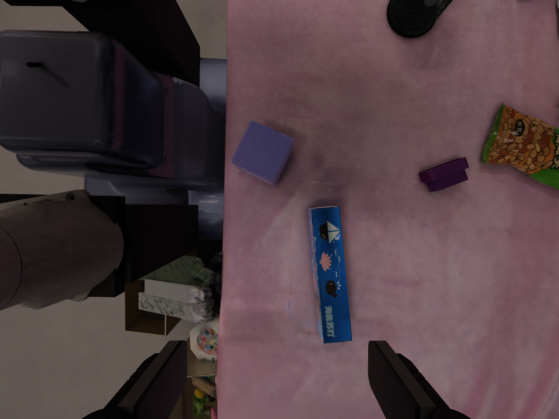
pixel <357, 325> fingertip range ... 0.352 m.
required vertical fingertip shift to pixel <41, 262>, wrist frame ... 0.003 m up.
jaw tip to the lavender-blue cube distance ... 0.265 m.
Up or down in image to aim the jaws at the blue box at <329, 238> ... Up.
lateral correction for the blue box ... Right.
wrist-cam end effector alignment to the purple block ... 0.272 m to the right, 0.126 m up.
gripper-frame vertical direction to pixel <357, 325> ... Down.
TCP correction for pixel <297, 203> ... 0.032 m to the right, 0.070 m up.
